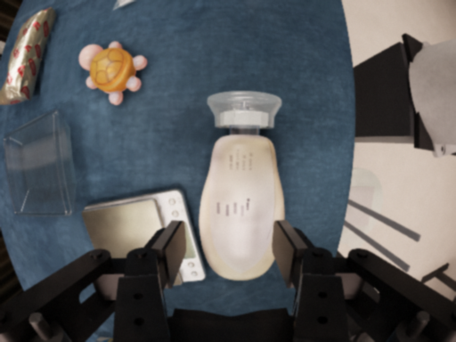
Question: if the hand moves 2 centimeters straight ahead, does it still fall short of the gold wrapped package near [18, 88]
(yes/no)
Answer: Yes

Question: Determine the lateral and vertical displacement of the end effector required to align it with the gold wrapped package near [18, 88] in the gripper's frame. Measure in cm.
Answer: Move the gripper 26.3 centimeters to the left and 13.8 centimeters up.

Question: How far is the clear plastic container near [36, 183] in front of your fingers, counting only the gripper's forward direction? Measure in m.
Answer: It's 0.048 meters.

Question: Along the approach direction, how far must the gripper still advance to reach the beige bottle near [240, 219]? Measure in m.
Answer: Still 0.031 meters.

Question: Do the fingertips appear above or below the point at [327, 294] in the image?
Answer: The fingertips appear above the point at [327, 294] in the image.

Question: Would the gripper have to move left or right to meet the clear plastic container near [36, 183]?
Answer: It's left for the clear plastic container near [36, 183].

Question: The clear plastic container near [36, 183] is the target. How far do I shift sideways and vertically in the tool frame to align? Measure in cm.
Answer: The in-plane displacement from the gripper axis to the clear plastic container near [36, 183] amounts to 22.3 centimeters to the left and 1.9 centimeters up.

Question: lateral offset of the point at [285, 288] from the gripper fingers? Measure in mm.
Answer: I'd say 68 millimeters to the right.

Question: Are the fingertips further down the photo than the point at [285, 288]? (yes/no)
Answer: No.

